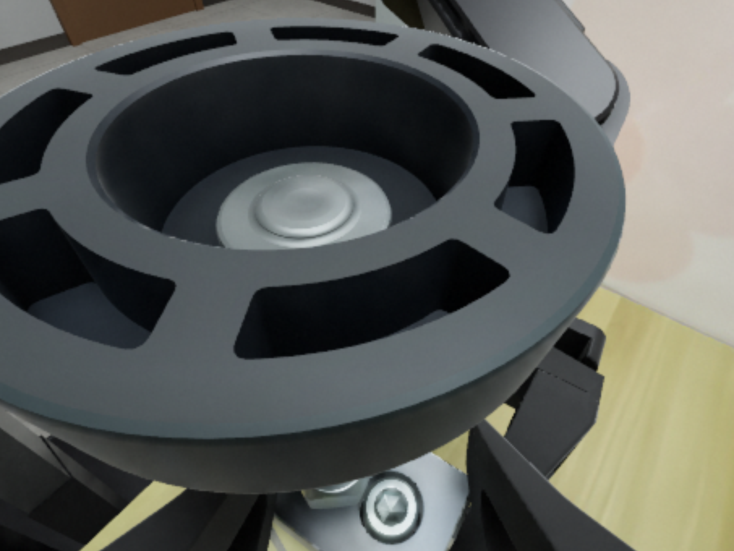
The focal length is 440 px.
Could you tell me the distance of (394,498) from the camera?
4.24 inches

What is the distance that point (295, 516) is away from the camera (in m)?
0.10

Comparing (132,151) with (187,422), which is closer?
(187,422)

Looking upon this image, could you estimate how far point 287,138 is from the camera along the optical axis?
59 millimetres

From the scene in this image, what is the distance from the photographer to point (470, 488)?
0.10 metres

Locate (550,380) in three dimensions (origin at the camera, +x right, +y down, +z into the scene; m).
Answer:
(0.056, 0.031, 0.134)

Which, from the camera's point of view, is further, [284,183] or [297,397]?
[284,183]

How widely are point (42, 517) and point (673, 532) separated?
0.65 meters

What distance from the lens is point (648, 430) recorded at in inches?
16.79

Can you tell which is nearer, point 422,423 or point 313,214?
point 422,423

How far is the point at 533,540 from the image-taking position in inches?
2.59

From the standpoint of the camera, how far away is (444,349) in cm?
2.4

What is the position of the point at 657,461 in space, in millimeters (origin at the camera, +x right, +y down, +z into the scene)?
(268, 169, 408)

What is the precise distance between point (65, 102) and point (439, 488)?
102 millimetres

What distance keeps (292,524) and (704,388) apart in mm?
512

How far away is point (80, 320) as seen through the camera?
1.40 inches

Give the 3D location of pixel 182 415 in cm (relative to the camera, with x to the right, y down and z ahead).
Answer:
(-0.9, 0.7, 2.2)

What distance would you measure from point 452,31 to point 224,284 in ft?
0.83

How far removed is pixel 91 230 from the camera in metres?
0.03
